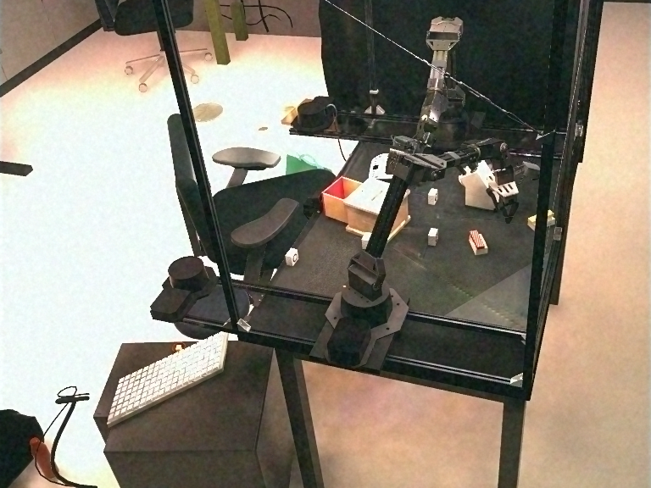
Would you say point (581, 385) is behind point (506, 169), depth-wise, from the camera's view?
yes
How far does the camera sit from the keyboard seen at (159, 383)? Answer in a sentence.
The keyboard seen at (159, 383) sits about 2.16 m away.
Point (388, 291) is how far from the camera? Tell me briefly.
1.87 m from the camera.
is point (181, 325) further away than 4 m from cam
no
